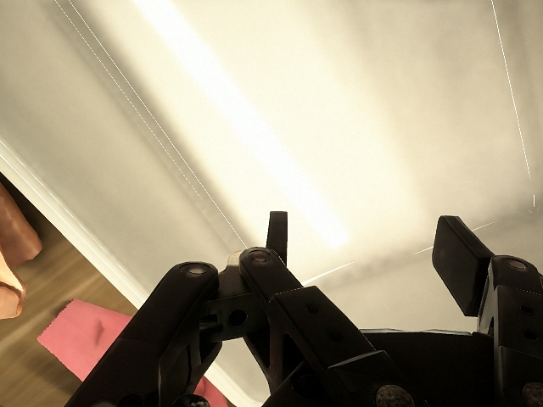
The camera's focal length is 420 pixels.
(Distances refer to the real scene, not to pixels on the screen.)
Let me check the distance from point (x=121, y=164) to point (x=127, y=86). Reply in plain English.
In the real scene, point (x=121, y=164) and point (x=127, y=86) are separated by 5.3 cm, point to point.
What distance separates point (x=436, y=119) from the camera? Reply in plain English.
Point (x=436, y=119) appears at a camera distance of 26.8 cm.
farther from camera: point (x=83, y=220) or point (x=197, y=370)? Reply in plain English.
Comparing point (x=197, y=370) and point (x=83, y=220), the more distant object is point (x=83, y=220).
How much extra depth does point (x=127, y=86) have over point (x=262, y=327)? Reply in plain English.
The front-to-back separation from point (x=262, y=327) back to point (x=127, y=86) is 14.1 cm.
